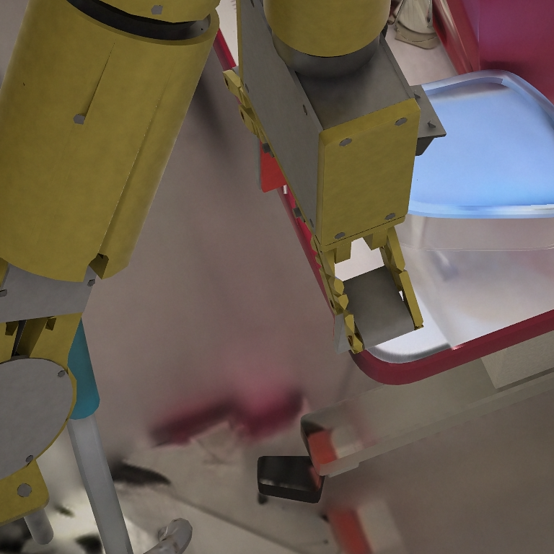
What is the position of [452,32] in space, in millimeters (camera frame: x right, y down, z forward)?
(117, -163, 1257)

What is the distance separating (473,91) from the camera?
1206 millimetres

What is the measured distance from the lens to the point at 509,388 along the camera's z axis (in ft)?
6.250

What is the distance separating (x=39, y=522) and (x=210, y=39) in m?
1.111

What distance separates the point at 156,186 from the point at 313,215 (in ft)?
0.345

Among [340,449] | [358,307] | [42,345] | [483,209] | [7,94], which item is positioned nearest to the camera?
[7,94]

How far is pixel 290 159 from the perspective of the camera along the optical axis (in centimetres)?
78.2

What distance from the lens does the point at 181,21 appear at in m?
0.642

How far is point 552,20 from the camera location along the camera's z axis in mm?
1189

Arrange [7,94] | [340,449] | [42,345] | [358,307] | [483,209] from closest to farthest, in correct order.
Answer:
[7,94] → [42,345] → [358,307] → [483,209] → [340,449]

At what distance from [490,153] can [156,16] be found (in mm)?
577

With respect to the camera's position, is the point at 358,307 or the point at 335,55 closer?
the point at 335,55

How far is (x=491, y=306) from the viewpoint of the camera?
3.998ft

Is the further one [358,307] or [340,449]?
[340,449]

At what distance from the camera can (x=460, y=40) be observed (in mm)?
1245

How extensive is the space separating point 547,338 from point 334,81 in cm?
113.6

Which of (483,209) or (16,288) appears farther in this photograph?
(483,209)

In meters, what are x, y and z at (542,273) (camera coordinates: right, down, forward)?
(0.173, -0.003, 1.228)

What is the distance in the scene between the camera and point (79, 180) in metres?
0.666

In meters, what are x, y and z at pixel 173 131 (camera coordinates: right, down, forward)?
(-0.037, -0.052, 0.675)

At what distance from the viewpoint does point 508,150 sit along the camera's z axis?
1.187 m

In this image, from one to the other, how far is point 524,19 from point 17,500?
0.697 metres

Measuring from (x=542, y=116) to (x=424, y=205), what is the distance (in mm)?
101
